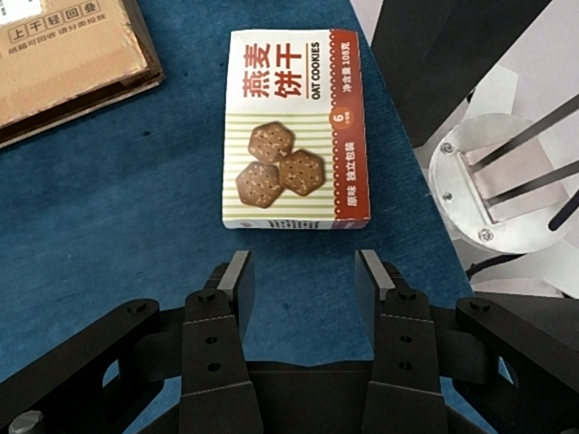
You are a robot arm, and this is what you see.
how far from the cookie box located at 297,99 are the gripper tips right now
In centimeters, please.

Around 16.1 cm

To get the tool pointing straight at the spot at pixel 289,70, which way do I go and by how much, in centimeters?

1.0 cm left / 9.8 cm up

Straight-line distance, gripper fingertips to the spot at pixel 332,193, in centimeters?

Around 11.1 cm

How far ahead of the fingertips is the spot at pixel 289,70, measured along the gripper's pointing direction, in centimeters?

Around 15.1 cm

